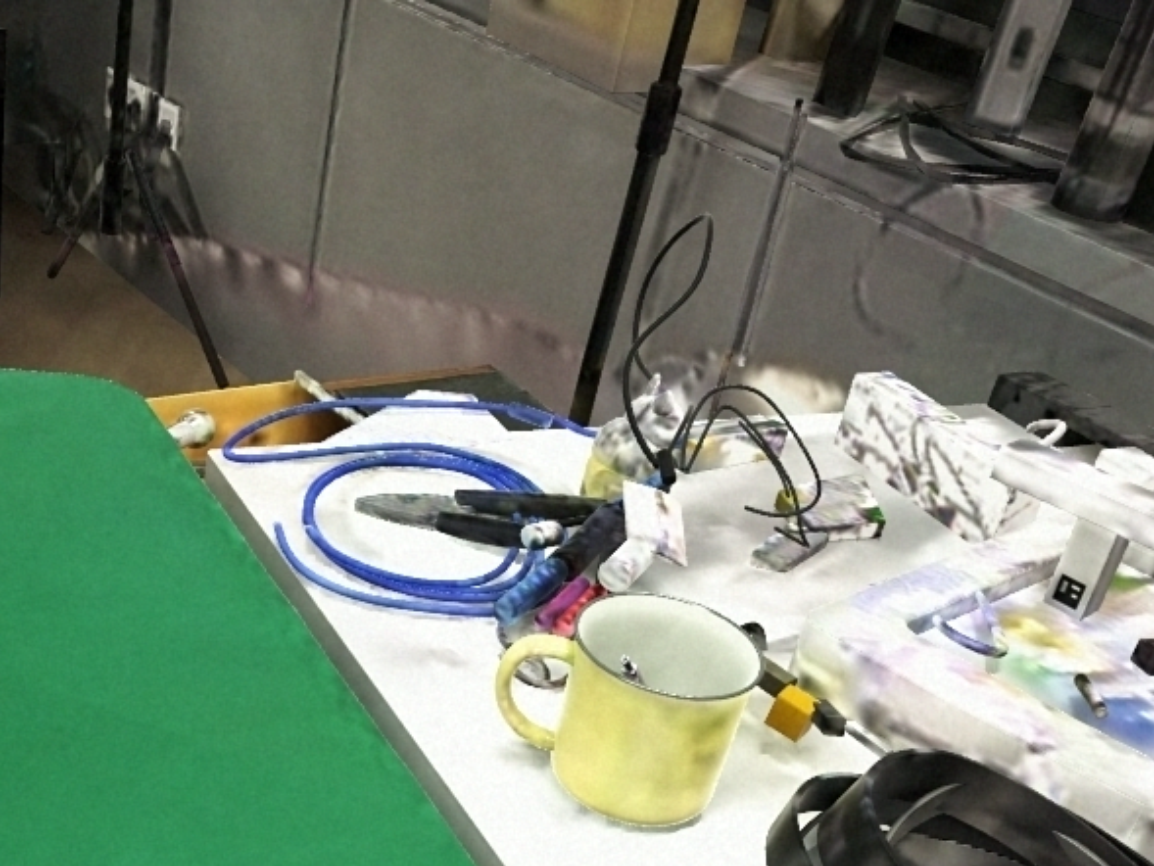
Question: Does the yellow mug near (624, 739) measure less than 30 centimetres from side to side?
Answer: Yes

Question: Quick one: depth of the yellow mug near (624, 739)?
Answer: 83.2 centimetres

